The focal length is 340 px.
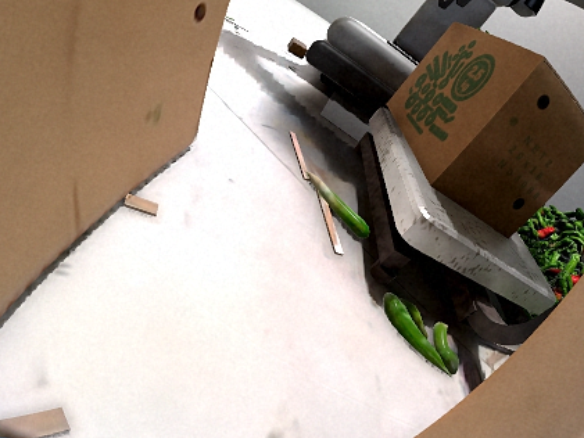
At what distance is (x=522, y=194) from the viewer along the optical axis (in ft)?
1.268

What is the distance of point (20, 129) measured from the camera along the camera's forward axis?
0.119 m

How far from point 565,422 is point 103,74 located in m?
0.293

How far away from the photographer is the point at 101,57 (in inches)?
6.05

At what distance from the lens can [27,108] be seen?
11.8cm

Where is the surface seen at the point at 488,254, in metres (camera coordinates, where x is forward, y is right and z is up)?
(0.338, 0.218, -0.044)

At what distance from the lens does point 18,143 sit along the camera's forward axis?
122 millimetres

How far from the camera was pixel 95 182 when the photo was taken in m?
0.198

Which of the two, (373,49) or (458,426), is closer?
(458,426)

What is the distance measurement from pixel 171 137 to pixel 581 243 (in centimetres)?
104.2

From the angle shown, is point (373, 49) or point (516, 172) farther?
point (373, 49)

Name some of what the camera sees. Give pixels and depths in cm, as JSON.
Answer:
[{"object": "digital scale", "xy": [444, 237], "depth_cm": 31.8}, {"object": "green pepper", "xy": [351, 219], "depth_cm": 40.0}, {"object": "cardboard offcut", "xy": [38, 426], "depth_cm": 11.7}]

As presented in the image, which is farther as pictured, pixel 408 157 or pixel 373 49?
pixel 373 49

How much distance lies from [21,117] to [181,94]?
0.543 ft

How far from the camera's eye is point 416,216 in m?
0.318

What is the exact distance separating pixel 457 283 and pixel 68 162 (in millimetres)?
414

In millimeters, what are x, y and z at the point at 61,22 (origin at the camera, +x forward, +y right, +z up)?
(113, -109, 83)

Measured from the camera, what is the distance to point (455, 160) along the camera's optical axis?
361mm
